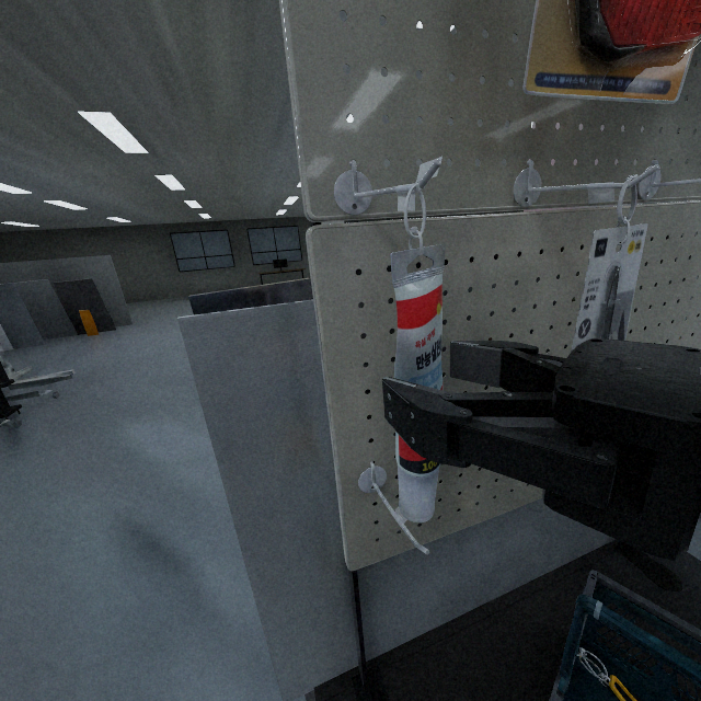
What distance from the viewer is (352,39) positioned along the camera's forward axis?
208mm

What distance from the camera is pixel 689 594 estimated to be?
540 mm

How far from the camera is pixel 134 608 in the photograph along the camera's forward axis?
1.38 m

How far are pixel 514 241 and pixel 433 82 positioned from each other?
0.510 feet

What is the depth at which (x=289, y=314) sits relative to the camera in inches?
11.16

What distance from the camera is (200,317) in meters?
0.26

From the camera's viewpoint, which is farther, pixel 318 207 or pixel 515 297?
pixel 515 297

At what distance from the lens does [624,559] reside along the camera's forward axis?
23.83 inches

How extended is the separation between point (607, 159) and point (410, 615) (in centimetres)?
67.2

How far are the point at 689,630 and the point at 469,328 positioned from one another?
1.595ft

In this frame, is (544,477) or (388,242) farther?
(388,242)

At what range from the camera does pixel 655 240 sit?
0.36 meters

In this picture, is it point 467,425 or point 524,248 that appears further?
point 524,248

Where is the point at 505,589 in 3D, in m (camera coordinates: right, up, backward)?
(0.289, -0.447, -0.560)

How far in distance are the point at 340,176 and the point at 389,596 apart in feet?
1.83

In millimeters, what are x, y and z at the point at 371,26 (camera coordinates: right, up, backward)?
(15, 226, -210)

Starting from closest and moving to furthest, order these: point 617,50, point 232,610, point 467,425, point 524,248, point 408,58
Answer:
point 467,425 < point 617,50 < point 408,58 < point 524,248 < point 232,610

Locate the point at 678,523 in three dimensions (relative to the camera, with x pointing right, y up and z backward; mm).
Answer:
(108, -57, -99)

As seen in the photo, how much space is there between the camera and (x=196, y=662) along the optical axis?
3.869 ft

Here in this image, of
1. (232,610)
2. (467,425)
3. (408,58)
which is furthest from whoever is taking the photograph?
(232,610)

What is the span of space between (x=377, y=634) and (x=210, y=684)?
3.812ft

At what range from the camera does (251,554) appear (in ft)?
1.15

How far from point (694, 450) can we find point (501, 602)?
654 mm
